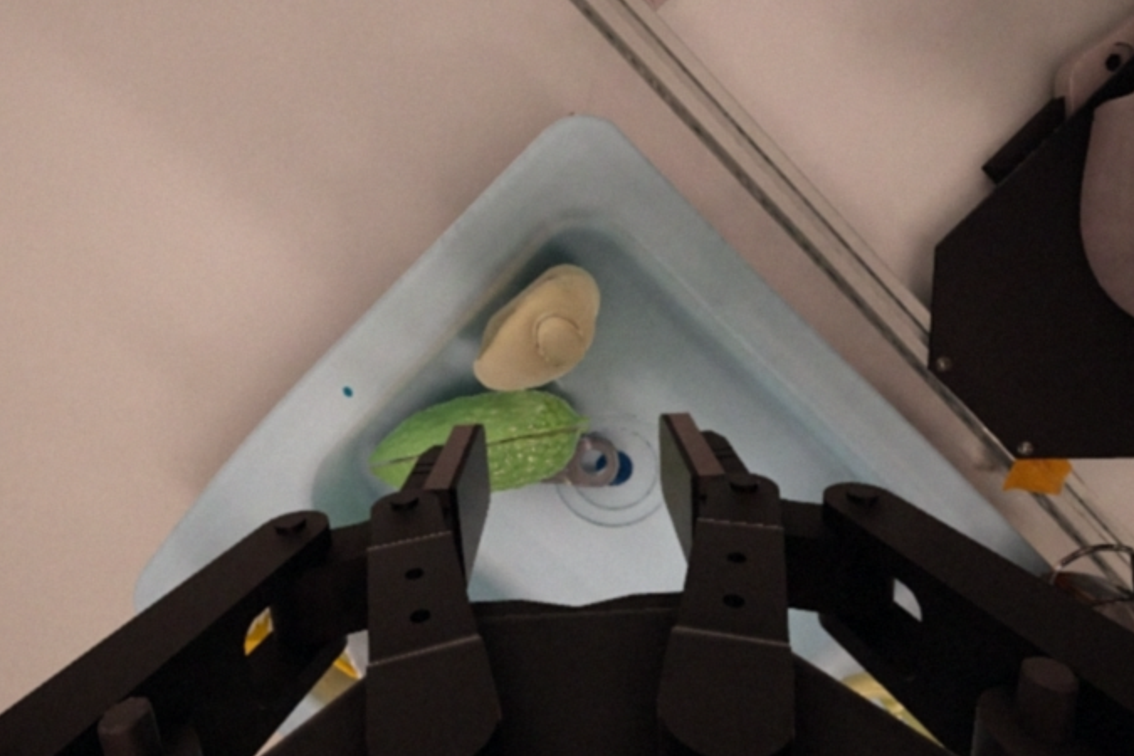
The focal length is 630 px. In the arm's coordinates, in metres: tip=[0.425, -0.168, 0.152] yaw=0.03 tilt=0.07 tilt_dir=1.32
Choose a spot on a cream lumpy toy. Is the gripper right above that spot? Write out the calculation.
Cream lumpy toy: pixel (513, 362)
Where the gripper would land: (563, 349)
Gap right in the picture: about -0.019 m
Gap up in the picture: about 0.013 m (measured parallel to the ground, though from here the point appears below the landing spot)
Picture right, in the arm's axes = (cos(yaw), sin(yaw)) = (cos(0.03), sin(0.03)) = (1.000, 0.030)
Picture up, in the arm's axes = (-sin(yaw), cos(yaw)) = (-0.030, 1.000)
Move = gap right * picture right + gap up * picture up = -0.019 * (1.000, 0.030) + 0.013 * (-0.030, 1.000) = (-0.019, 0.012) m
New position = tip + move = (0.425, -0.168) + (-0.019, 0.012) = (0.406, -0.156) m
Length of the move = sqrt((-0.019)^2 + 0.012^2) = 0.022 m
Lined up (within 0.02 m)? 0.022 >= 0.02, so no
